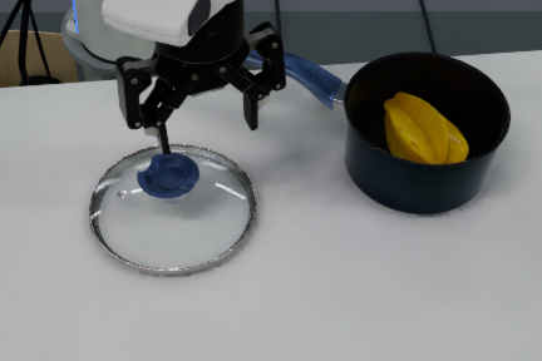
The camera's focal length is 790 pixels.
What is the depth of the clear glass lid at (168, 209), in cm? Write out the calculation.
Real span: about 17.1 cm
Edge pixels: (89, 209), (256, 209)
Apparent span = 256 - 89 = 167 px
Distance from the camera = focal length * real span / apparent span = 790 * 17.1 / 167 = 80.9 cm
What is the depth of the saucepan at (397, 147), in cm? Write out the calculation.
Real span: about 17.7 cm
Edge pixels: (397, 54), (397, 210)
Apparent span = 210 - 54 = 156 px
Distance from the camera = focal length * real span / apparent span = 790 * 17.7 / 156 = 89.6 cm
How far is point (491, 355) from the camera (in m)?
0.745
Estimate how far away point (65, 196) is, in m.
0.834
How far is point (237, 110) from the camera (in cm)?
92.7
